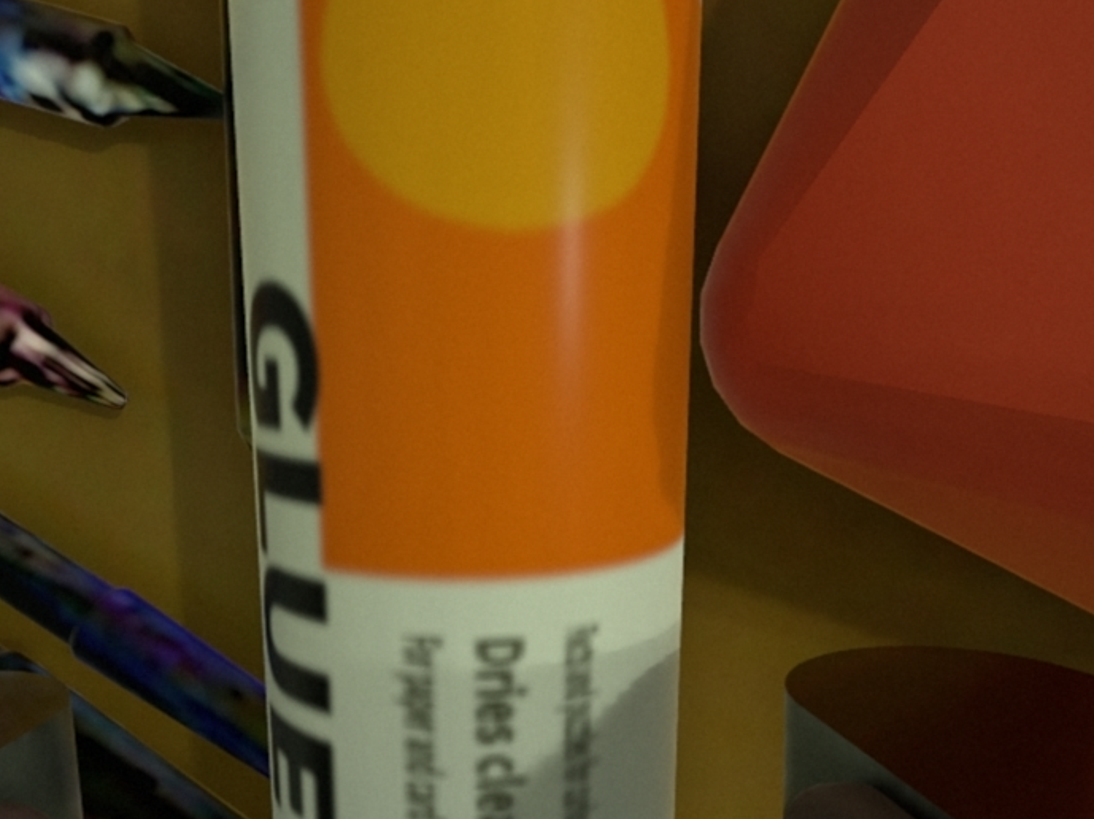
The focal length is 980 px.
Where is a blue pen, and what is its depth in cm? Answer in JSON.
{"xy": [30, 30], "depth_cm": 9.6}
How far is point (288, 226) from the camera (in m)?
0.069
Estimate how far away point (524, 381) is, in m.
0.067
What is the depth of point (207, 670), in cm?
10.8
